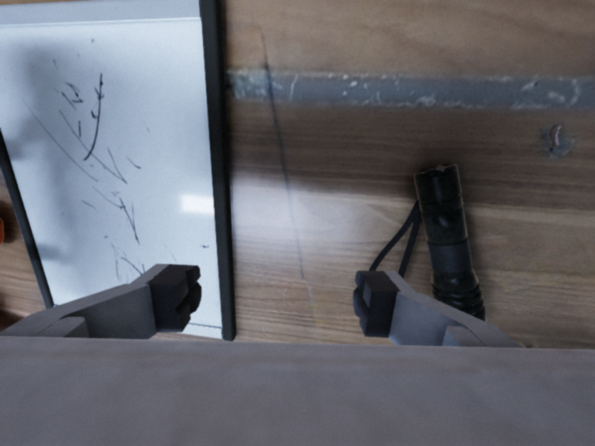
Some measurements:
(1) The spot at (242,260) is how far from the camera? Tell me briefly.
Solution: 208 millimetres.
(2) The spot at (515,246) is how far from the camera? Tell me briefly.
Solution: 172 millimetres.
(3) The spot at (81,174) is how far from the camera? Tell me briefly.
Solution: 197 millimetres.
